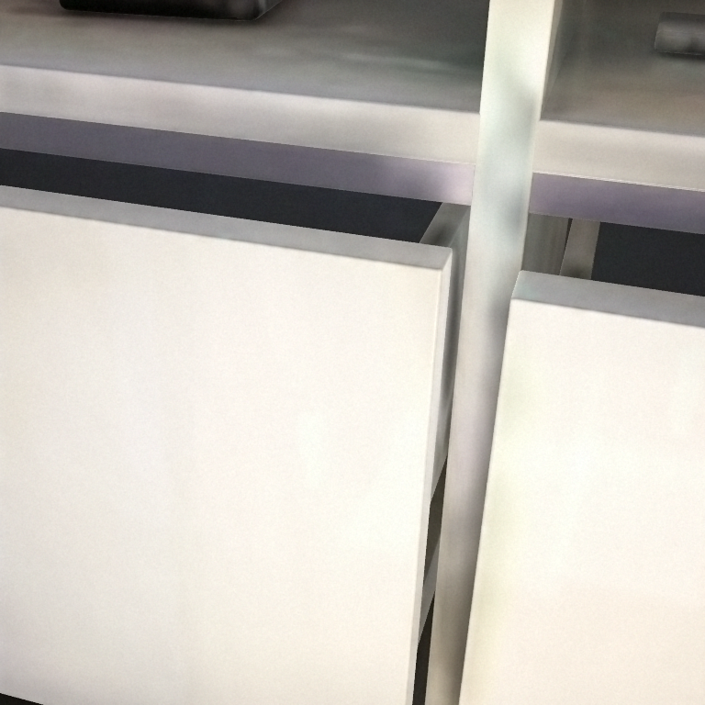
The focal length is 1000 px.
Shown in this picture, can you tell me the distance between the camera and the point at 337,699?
0.417m

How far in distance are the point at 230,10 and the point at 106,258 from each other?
14.5cm

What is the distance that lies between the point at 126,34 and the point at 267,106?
0.104 meters

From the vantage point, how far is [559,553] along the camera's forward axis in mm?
349

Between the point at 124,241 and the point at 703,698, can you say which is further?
the point at 703,698

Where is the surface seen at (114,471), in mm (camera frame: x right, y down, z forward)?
(-93, 47, 391)

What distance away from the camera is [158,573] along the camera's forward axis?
1.347 ft

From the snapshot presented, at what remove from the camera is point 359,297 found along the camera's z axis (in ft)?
1.065

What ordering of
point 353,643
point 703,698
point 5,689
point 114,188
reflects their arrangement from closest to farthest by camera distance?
point 703,698 → point 353,643 → point 5,689 → point 114,188

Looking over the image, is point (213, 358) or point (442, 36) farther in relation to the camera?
point (442, 36)

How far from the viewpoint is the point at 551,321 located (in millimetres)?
309

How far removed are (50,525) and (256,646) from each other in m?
0.100

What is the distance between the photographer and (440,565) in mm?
409

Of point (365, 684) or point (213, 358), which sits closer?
point (213, 358)

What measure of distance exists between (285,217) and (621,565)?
437 millimetres

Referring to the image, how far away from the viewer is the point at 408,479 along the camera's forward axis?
0.353 m

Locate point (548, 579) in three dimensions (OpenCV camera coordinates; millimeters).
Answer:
(70, 81, 356)

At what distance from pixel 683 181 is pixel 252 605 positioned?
0.760 ft

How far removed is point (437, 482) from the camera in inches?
18.97

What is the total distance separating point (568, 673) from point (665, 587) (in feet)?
0.185

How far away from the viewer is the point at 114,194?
0.751 metres

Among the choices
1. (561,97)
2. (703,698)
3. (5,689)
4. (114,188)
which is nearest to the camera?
(561,97)

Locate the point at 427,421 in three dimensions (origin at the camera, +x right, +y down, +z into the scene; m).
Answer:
(0.026, 0.024, 0.340)
